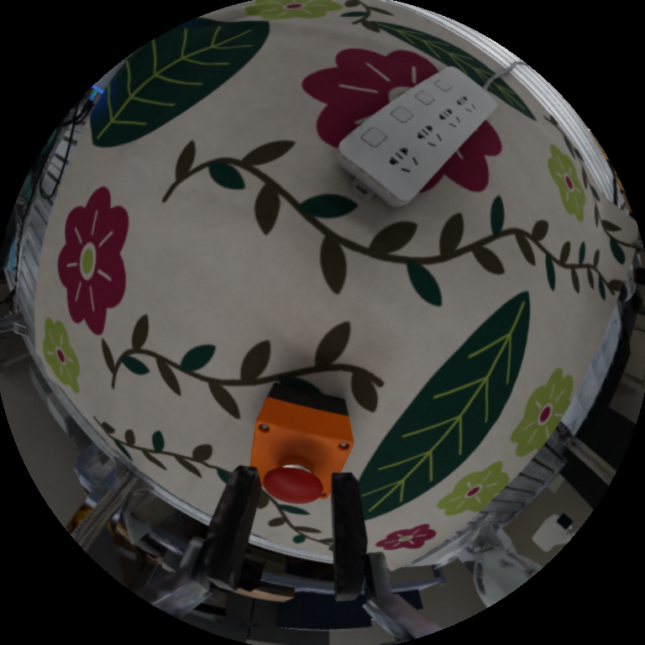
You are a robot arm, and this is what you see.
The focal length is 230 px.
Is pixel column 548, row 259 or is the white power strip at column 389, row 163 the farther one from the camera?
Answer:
pixel column 548, row 259
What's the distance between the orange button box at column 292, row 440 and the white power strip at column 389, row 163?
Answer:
roughly 21.7 cm
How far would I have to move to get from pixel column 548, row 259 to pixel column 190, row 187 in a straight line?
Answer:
roughly 41.1 cm
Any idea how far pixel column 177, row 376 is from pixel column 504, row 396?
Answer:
roughly 38.4 cm
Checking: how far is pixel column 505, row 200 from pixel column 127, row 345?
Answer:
roughly 45.6 cm
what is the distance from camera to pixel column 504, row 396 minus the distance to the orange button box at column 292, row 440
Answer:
roughly 6.6 cm
